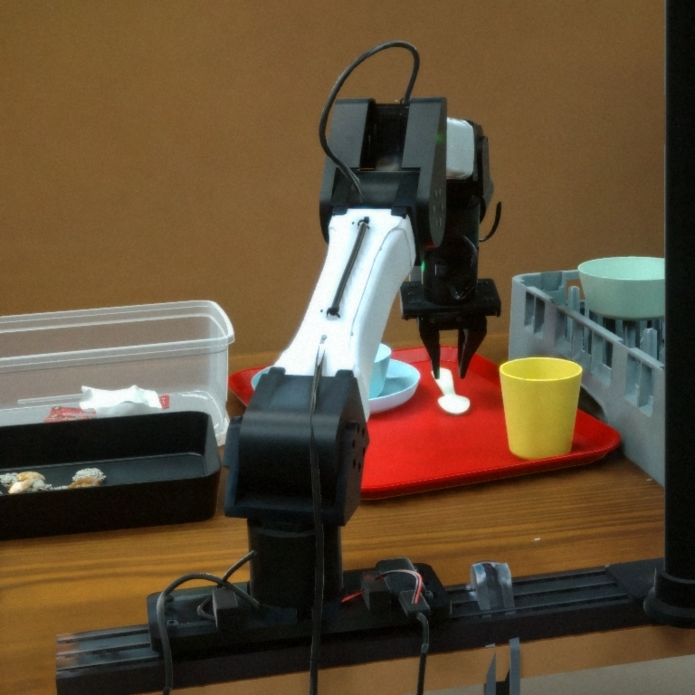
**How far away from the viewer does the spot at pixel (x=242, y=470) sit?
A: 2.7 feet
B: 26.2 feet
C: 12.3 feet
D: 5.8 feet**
A

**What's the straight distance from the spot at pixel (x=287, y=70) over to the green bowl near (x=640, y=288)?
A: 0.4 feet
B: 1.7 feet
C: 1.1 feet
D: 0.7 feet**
B

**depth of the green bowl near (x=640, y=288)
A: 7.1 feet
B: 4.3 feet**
B

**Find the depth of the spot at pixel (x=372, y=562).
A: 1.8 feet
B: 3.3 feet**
B

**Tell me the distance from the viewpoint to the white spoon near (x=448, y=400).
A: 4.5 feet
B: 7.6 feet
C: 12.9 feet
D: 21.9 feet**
A

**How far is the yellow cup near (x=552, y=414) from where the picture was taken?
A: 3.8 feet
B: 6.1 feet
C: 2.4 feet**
A

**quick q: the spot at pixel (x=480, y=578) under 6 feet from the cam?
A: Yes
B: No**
A

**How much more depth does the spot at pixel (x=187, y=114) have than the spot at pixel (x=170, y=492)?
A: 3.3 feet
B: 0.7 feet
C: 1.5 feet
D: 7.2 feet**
C

